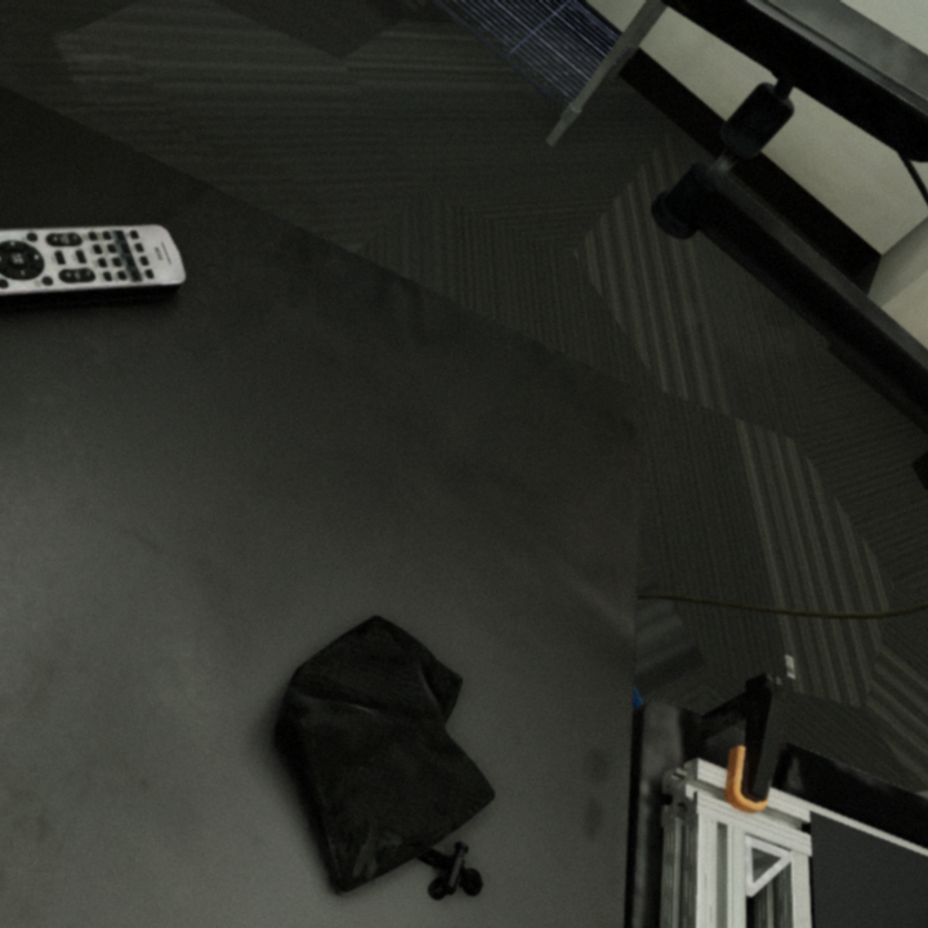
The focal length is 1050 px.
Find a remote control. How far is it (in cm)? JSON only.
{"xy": [106, 253], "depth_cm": 64.7}
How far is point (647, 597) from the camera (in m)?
1.263
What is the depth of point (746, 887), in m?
0.653
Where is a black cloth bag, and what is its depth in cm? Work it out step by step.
Pixel: (382, 723)
Opposite edges: (339, 636), (445, 894)
Span in pixels = sqrt((445 - 339)**2 + (894 - 636)**2) = 279 px
True span ~ 15.0 cm
Depth = focal length * true span / span in pixels = 1050 * 15.0 / 279 = 56.5 cm
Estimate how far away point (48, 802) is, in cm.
49.8
